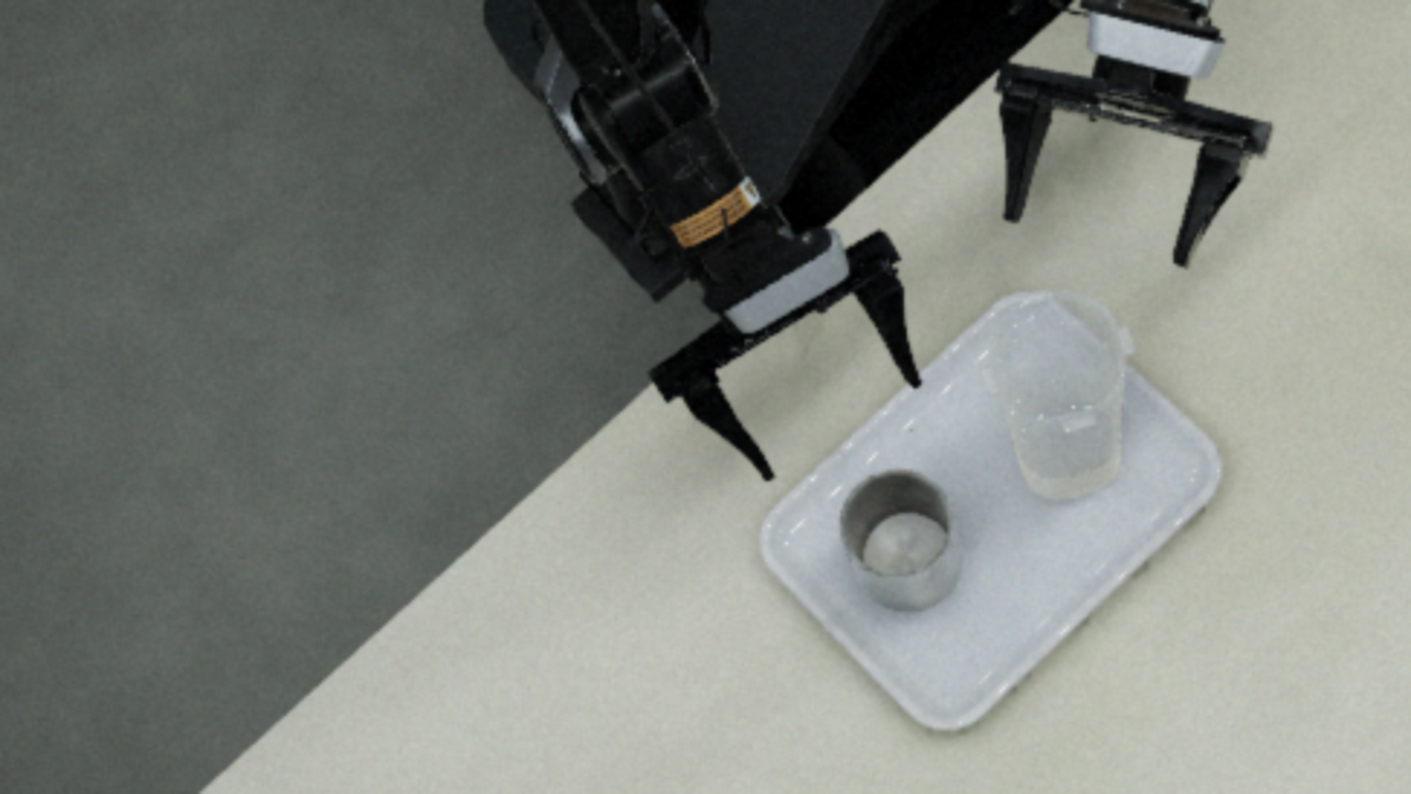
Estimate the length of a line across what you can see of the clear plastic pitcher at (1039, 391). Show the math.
Physical size ≈ 8.1 cm
Opposite edges: (985, 385), (1123, 402)
Size in pixels = sqrt((1123 - 985)^2 + (402 - 385)^2) = 139 px
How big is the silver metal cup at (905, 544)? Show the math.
Physical size ≈ 9.3 cm
Opposite edges: (875, 475), (932, 604)
Size in pixels = sqrt((932 - 875)^2 + (604 - 475)^2) = 141 px
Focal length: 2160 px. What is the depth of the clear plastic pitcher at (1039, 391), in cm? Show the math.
Depth = focal length * physical size / size in pixels = 2160 * 8.1 / 139 = 125.9 cm
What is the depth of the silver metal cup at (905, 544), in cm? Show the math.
Depth = focal length * physical size / size in pixels = 2160 * 9.3 / 141 = 142.5 cm
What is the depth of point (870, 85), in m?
1.82
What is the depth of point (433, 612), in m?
1.44
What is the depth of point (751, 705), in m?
1.38
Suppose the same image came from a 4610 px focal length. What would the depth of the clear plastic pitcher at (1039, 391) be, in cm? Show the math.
Depth = focal length * physical size / size in pixels = 4610 * 8.1 / 139 = 268.6 cm
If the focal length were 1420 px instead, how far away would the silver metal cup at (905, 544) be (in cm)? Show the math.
Depth = focal length * physical size / size in pixels = 1420 * 9.3 / 141 = 93.7 cm
